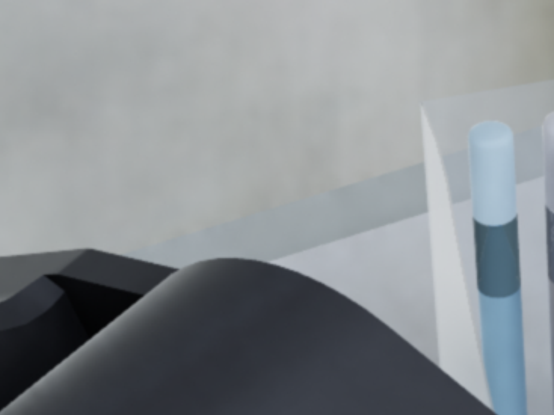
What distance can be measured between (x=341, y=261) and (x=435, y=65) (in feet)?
0.216

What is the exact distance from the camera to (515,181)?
1.678ft

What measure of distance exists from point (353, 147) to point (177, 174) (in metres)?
0.052

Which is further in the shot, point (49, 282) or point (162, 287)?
point (49, 282)

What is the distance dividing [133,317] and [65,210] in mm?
427

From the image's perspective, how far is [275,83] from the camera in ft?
2.349

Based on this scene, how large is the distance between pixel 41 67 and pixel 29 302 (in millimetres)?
375

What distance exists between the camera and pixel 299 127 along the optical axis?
727 millimetres

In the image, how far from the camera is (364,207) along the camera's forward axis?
28.89 inches

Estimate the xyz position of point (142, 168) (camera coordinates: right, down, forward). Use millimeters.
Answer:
(-36, -11, 714)

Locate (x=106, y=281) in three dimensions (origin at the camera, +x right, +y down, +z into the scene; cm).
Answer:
(-2.0, 0.9, 31.1)

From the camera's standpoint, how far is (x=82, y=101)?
0.696 meters

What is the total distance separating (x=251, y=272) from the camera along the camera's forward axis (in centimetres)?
28.6

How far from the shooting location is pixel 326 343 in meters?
0.276

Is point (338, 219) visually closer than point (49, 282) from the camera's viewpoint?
No

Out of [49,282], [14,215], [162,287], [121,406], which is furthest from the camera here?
[14,215]

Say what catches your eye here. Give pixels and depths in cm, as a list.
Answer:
- light blue cylinder [506, 384]: 53.6 cm

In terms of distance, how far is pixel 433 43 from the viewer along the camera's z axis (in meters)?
0.729
